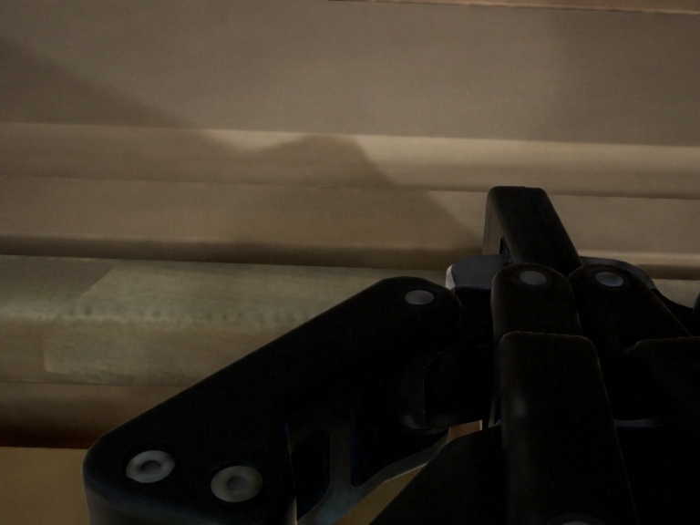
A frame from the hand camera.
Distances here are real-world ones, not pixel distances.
Find the distance between the spot at pixel 313,356 and the spot at pixel 363,166. -> Estimated: 11.5 cm.
camera to the spot at pixel 363,166 longer than camera to the spot at pixel 629,76? -> Nope
Who's farther from the camera here, the spot at pixel 89,29 or the spot at pixel 313,356? -> The spot at pixel 89,29 lies farther out.
Which of these is closer to the viewer: the spot at pixel 246,209 or the spot at pixel 77,1? -> The spot at pixel 246,209 is in front.
How far from the camera would you say the spot at pixel 371,76 is? -> That's 24.3 cm.
Between the spot at pixel 629,76 and the spot at pixel 89,29, how far is it? -> Best guess: 16.9 cm.
Give an estimate of the distance between the spot at pixel 77,1 and the spot at pixel 371,76. -> Close to 10.8 cm.
